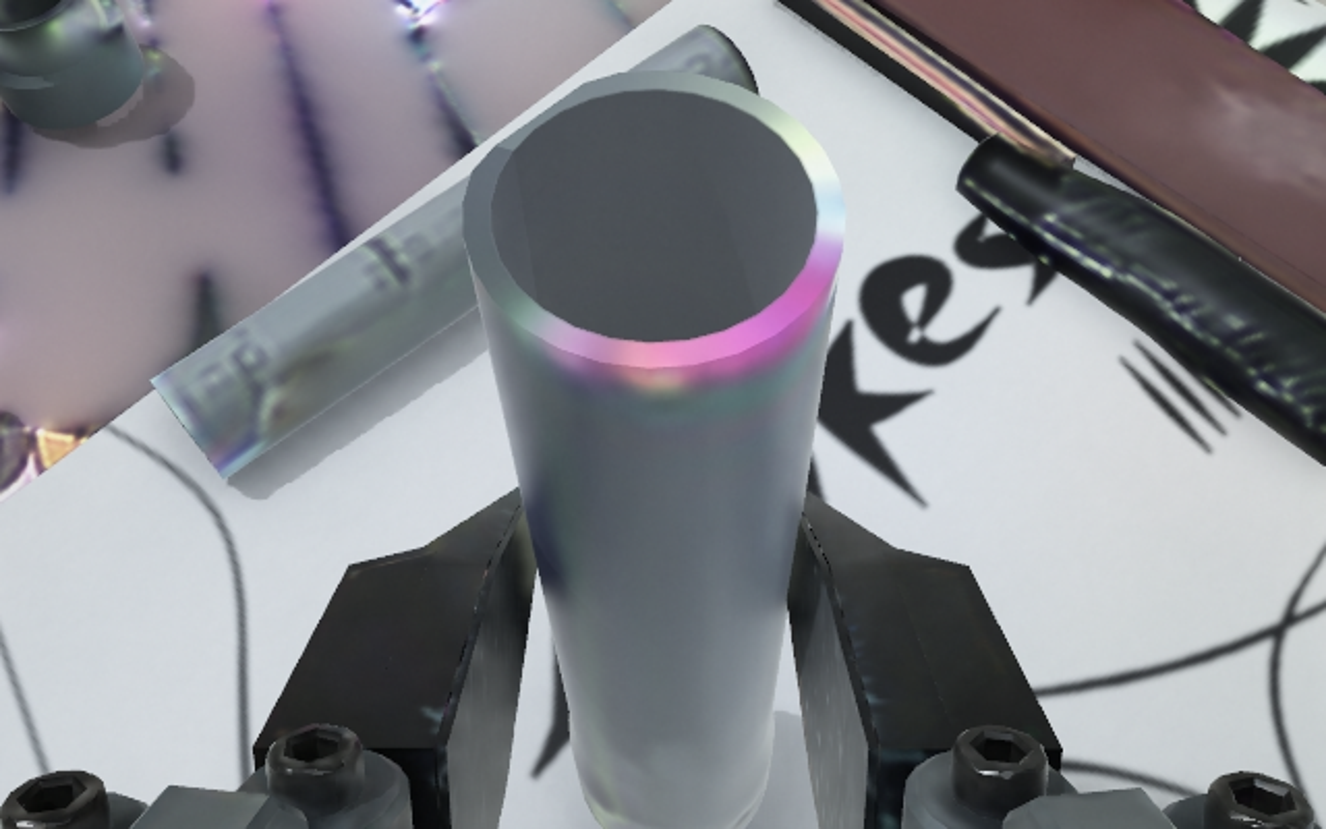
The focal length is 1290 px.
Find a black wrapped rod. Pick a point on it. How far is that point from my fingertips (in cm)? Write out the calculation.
Where the fingertips would meet: at (659, 510), depth: about 13.9 cm
Black wrapped rod: at (1223, 340), depth: about 22.7 cm
Forward = object depth - fingertip depth = 22.7 - 13.9 = 8.8 cm
Right of the fingertips: about 9.9 cm
Down from the fingertips: about -2.3 cm
Straight-line distance = sqrt(forward^2 + right^2 + down^2) = sqrt(8.8^2 + 9.9^2 + (-2.3)^2) = 13.4 cm
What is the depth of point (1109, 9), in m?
0.270
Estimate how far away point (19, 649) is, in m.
0.213
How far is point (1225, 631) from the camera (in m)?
0.207
